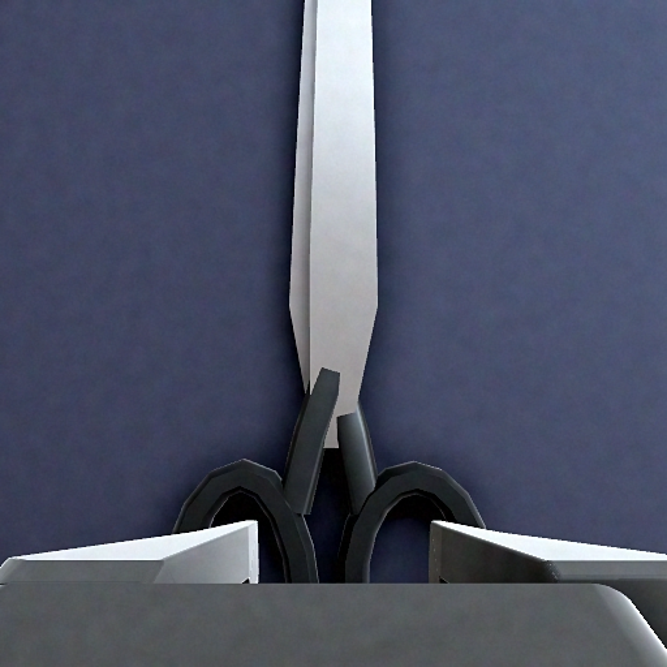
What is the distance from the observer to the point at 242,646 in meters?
0.07

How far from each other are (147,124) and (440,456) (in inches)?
4.54

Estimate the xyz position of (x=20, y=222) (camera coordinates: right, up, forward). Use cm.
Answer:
(-8.2, 2.9, 19.4)

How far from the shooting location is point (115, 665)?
69 millimetres

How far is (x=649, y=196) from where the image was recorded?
0.20 m

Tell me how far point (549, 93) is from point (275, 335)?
0.10 meters

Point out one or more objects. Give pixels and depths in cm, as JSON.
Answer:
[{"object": "scissors", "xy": [345, 226], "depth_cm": 18.6}]

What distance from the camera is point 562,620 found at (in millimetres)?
72

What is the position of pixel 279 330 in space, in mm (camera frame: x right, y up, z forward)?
(-14, 1, 192)

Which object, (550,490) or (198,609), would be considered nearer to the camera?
(198,609)

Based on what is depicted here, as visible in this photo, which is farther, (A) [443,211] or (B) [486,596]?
(A) [443,211]

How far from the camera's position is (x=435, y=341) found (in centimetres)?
19.1

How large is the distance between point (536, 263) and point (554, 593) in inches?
5.06

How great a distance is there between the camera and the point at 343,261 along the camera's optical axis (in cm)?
18.5

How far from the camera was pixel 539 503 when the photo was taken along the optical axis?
7.39 inches

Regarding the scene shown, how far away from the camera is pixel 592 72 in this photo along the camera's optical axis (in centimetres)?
19.8

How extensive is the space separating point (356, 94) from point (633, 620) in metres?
0.15
